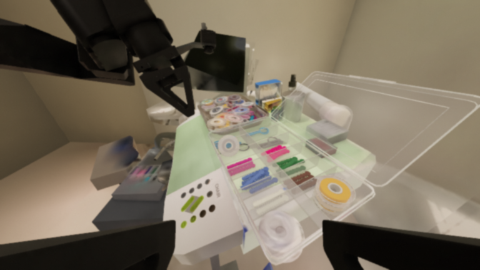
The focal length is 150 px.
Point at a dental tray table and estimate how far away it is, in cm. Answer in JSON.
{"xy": [202, 217], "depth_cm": 25.0}
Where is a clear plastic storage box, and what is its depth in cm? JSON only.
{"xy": [369, 132], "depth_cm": 26.0}
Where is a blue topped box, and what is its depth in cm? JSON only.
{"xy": [269, 90], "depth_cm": 53.3}
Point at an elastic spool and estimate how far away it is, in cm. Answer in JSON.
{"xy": [327, 210], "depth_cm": 21.5}
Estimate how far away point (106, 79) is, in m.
0.396
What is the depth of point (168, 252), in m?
0.065
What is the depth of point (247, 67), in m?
0.805
